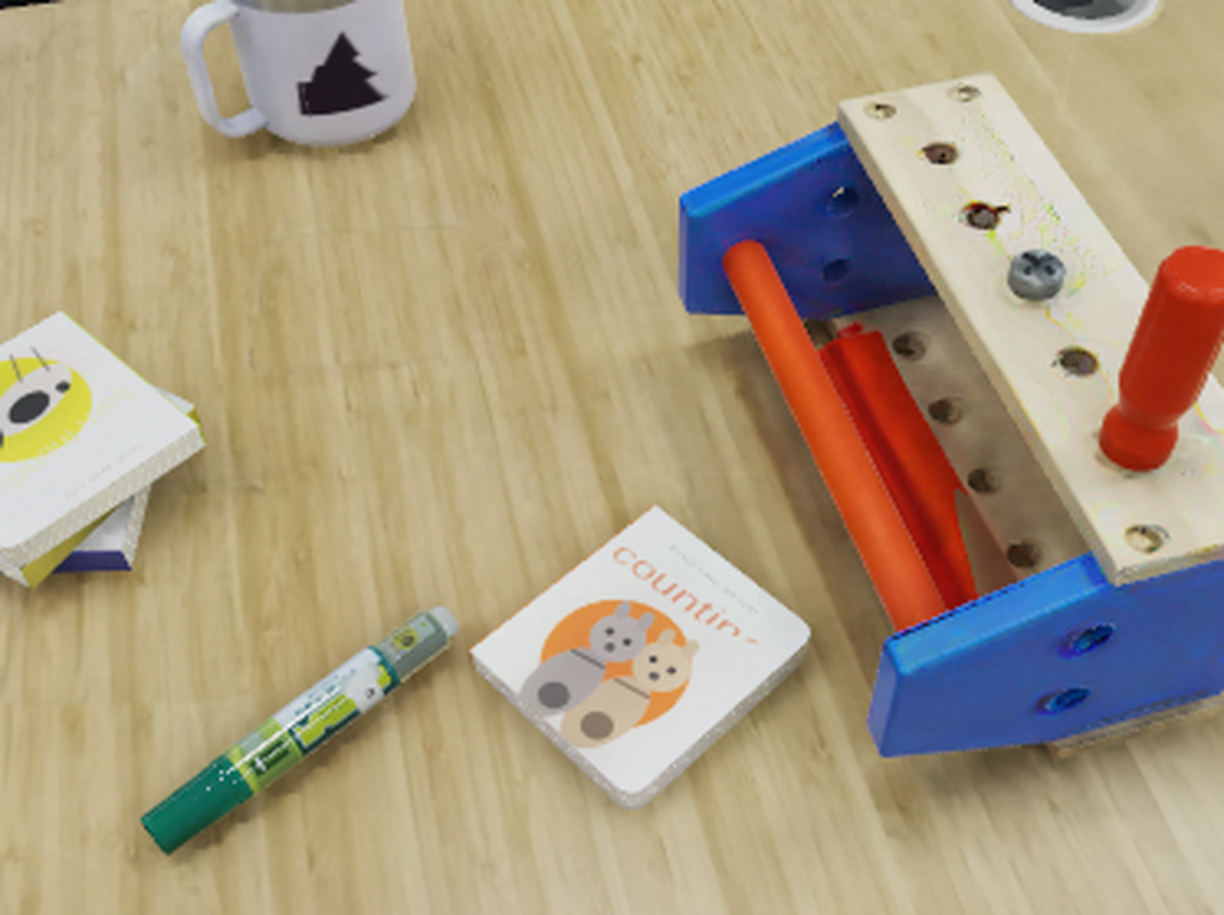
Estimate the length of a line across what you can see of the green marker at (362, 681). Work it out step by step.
Physical size ≈ 9.7 cm
Edges: (240, 773), (452, 614)
Size in pixels = √((452 − 240)² + (773 − 614)²) = 265 px
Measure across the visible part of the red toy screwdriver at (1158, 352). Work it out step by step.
Physical size ≈ 2.4 cm
Edges: (1132, 341), (1207, 374)
Size in pixels = √((1207 − 1132)² + (374 − 341)²) = 82 px
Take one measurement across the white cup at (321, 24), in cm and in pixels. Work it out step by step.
Physical size ≈ 11.0 cm
Edges: (180, 47), (403, 11)
Size in pixels = √((403 − 180)² + (47 − 11)²) = 226 px
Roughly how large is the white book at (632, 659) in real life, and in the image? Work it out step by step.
Physical size ≈ 10.1 cm
Edges: (547, 737), (734, 567)
Size in pixels = √((734 − 547)² + (737 − 567)²) = 253 px
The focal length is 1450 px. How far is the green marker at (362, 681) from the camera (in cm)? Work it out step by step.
Distance = focal length × physical size ÷ size in pixels = 1450 × 9.7 ÷ 265 = 53.1 cm
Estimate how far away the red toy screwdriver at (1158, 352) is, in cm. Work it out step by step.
Distance = focal length × physical size ÷ size in pixels = 1450 × 2.4 ÷ 82 = 42.4 cm
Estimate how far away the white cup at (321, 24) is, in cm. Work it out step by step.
Distance = focal length × physical size ÷ size in pixels = 1450 × 11.0 ÷ 226 = 70.6 cm
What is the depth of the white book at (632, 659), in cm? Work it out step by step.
Distance = focal length × physical size ÷ size in pixels = 1450 × 10.1 ÷ 253 = 57.9 cm
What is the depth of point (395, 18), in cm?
73.6
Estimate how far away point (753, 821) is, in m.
0.523
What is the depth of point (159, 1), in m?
0.853
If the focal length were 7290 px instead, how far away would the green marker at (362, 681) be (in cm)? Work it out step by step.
Distance = focal length × physical size ÷ size in pixels = 7290 × 9.7 ÷ 265 = 266.8 cm
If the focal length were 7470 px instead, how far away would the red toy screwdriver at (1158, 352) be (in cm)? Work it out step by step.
Distance = focal length × physical size ÷ size in pixels = 7470 × 2.4 ÷ 82 = 218.6 cm
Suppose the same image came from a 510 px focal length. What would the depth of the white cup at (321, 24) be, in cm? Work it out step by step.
Distance = focal length × physical size ÷ size in pixels = 510 × 11.0 ÷ 226 = 24.8 cm
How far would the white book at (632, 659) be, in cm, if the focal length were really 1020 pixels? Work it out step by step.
Distance = focal length × physical size ÷ size in pixels = 1020 × 10.1 ÷ 253 = 40.7 cm
